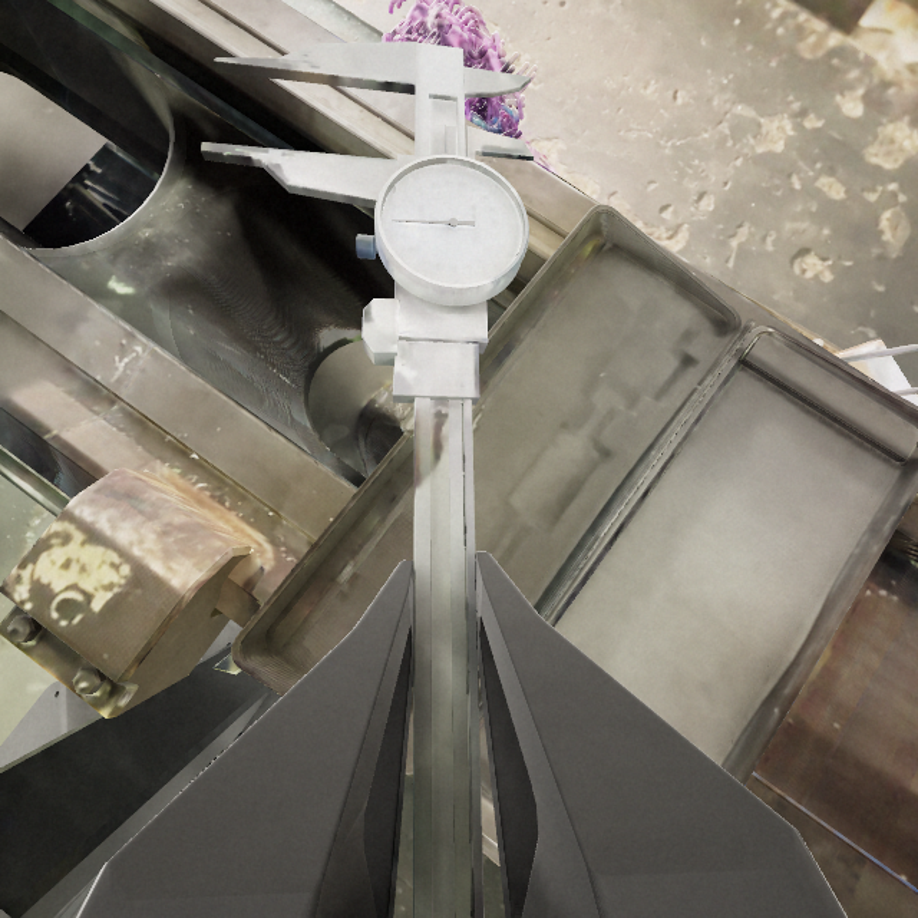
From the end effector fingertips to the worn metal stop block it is 7.0 inches.
